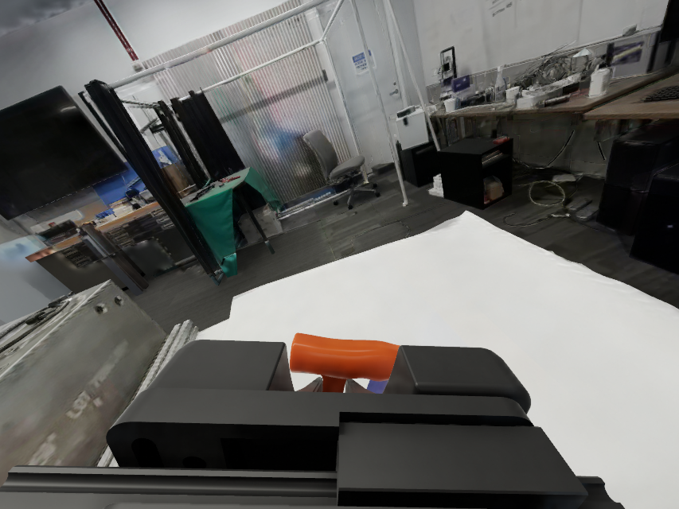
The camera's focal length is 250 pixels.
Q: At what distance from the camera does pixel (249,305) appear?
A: Around 59.4 centimeters.
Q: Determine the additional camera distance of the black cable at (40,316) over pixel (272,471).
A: About 38.9 centimeters further away.
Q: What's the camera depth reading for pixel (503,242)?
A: Roughly 45.2 centimeters from the viewpoint.
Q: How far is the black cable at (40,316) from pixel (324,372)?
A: I'd say 57.9 centimeters.
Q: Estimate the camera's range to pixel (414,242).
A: Pixel (414,242) sits about 56.8 centimeters away.
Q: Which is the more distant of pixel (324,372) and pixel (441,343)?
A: The more distant is pixel (441,343).
